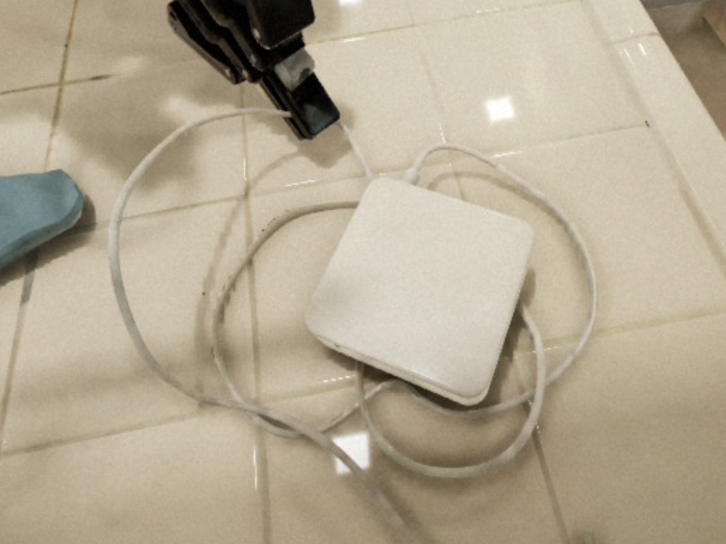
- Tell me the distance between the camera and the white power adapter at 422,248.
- 22.1 cm
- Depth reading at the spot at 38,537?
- 21.8 cm
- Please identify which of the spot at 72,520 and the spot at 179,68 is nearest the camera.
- the spot at 72,520
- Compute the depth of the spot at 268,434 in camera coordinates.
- 22.6 cm
